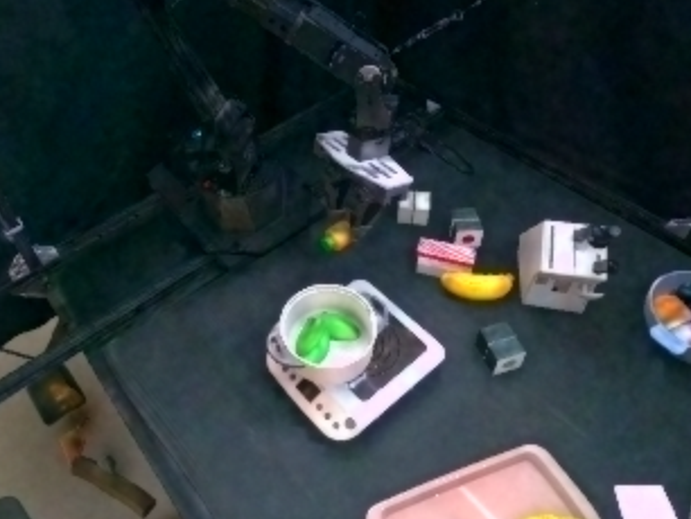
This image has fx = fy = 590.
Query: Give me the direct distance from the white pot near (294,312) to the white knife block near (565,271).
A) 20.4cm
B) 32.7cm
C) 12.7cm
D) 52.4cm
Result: B) 32.7cm
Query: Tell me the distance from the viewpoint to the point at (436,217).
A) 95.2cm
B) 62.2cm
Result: A) 95.2cm
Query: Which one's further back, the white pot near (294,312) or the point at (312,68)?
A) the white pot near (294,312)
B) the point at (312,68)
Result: B) the point at (312,68)
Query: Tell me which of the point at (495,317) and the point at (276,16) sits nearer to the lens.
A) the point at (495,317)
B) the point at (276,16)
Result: B) the point at (276,16)
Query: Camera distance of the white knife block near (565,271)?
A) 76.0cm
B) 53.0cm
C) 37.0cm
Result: A) 76.0cm
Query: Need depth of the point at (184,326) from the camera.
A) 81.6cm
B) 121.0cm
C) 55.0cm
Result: A) 81.6cm
